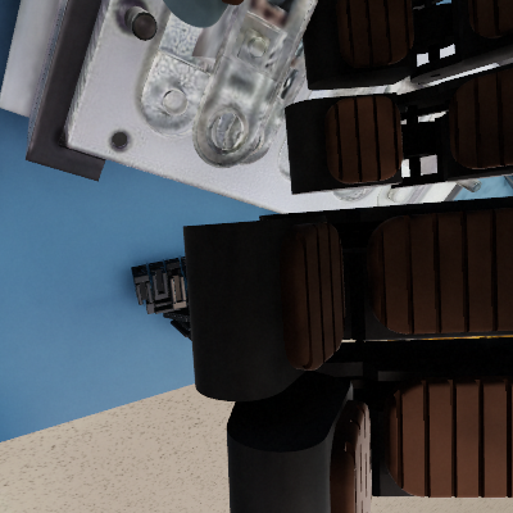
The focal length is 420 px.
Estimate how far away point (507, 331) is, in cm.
6.3
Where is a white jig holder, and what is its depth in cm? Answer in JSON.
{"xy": [53, 87], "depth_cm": 11.2}
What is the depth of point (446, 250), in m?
0.060
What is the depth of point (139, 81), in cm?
11.6
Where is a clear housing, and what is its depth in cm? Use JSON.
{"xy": [258, 37], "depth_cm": 9.1}
